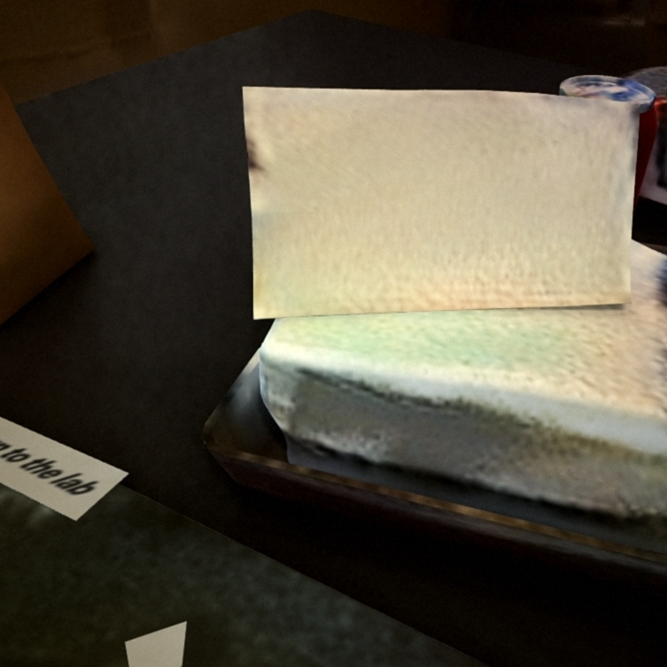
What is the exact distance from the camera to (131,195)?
1.889 feet

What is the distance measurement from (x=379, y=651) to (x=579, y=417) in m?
0.12

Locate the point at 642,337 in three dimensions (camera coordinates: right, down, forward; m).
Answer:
(0.128, 0.002, 0.334)

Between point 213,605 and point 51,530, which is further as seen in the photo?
point 51,530

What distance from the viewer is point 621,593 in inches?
12.24

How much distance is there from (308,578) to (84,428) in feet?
0.49

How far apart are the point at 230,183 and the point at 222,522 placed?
0.32 m

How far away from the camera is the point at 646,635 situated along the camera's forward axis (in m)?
0.30

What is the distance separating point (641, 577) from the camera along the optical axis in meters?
0.30

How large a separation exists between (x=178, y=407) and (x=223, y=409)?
0.199 ft

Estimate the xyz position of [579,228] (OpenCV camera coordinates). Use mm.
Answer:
(107, -46, 350)

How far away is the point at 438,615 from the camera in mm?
302

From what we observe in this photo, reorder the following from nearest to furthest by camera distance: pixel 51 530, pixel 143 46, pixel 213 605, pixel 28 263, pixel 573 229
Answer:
pixel 213 605 < pixel 51 530 < pixel 573 229 < pixel 28 263 < pixel 143 46

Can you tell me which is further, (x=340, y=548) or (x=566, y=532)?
(x=340, y=548)

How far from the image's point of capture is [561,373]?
308 millimetres

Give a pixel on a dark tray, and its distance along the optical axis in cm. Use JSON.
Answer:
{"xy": [259, 440], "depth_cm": 36.0}

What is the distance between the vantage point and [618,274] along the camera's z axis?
1.152ft

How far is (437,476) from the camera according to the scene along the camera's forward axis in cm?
32.8
